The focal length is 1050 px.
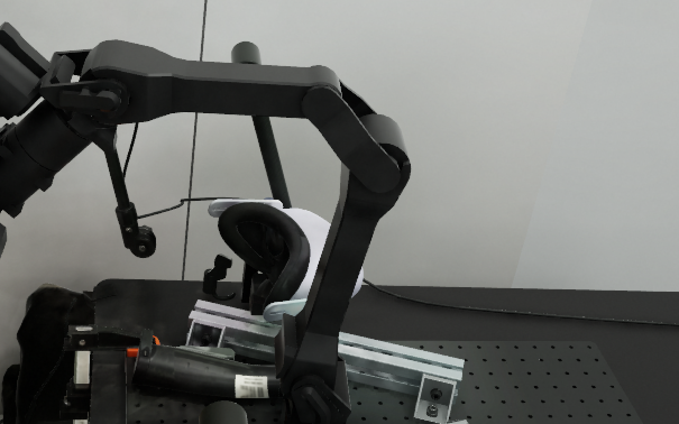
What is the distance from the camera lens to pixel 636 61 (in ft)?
6.934

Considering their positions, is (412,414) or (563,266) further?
(563,266)

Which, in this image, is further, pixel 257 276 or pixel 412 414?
pixel 257 276

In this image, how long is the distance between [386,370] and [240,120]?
2.783 feet

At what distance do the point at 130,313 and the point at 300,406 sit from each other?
32.4 cm

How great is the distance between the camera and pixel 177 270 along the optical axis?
2.112 m

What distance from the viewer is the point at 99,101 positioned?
891 millimetres

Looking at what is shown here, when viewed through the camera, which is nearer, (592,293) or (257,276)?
(257,276)

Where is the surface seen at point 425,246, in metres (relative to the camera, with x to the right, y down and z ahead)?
(0.184, 0.073, 2.237)

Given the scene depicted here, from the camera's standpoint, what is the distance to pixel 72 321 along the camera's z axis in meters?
1.942

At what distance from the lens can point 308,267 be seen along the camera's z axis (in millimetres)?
1221

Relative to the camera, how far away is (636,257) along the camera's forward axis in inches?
94.83

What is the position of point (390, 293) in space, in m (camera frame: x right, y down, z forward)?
(0.068, 0.110, 1.422)

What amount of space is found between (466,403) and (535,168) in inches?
40.73

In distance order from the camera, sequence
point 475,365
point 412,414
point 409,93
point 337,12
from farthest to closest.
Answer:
point 409,93 → point 337,12 → point 475,365 → point 412,414

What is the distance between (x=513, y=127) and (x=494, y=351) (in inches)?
34.39

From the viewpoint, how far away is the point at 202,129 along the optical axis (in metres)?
1.953

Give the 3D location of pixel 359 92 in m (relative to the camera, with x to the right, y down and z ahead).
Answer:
(0.038, -0.228, 1.994)

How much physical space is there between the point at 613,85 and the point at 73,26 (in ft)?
3.514

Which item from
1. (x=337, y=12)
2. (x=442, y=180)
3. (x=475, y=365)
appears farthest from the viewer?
(x=442, y=180)

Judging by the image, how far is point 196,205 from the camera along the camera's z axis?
204.0 cm

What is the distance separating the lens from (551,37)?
6.672 feet

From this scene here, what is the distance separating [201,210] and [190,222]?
0.114ft
